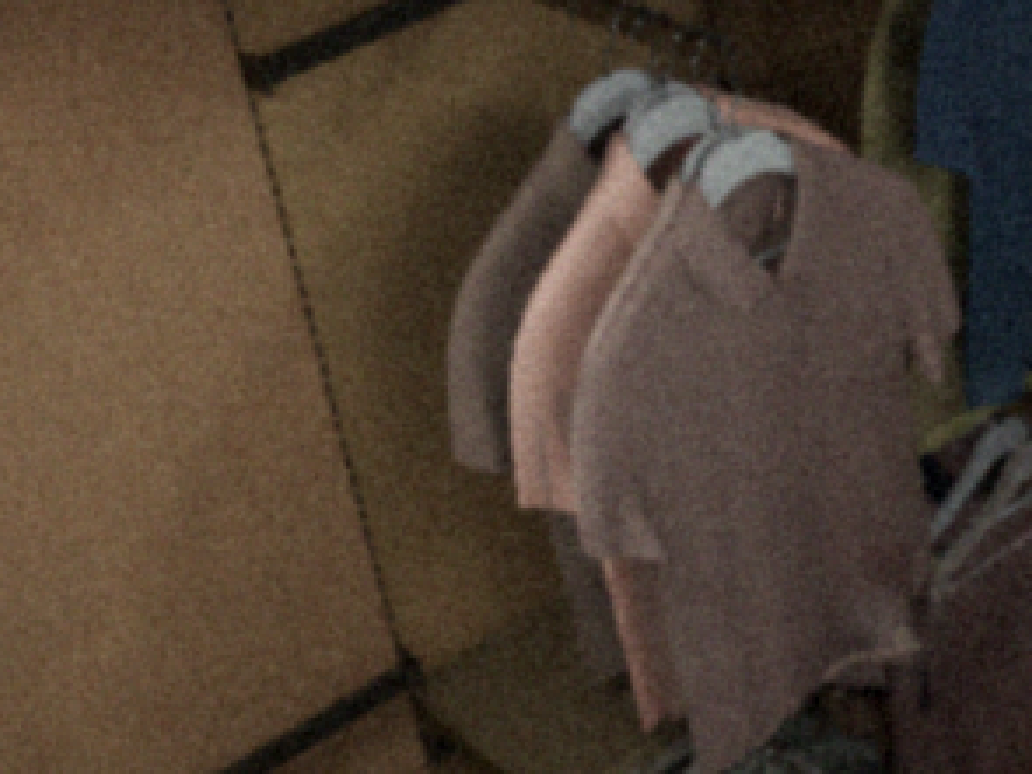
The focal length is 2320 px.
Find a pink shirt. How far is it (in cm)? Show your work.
Position in the image: (774, 471)
Edges: (448, 373), (909, 411)
Size in the image = √((909 - 448)² + (411 - 373)²) = 463 px
Actual size ≈ 51.8 cm
Depth = focal length · actual size / size in the image = 2320 · 51.8 / 463 = 259.6 cm
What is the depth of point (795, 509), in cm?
246.6
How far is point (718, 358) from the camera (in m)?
2.300
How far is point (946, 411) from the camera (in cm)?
271.3
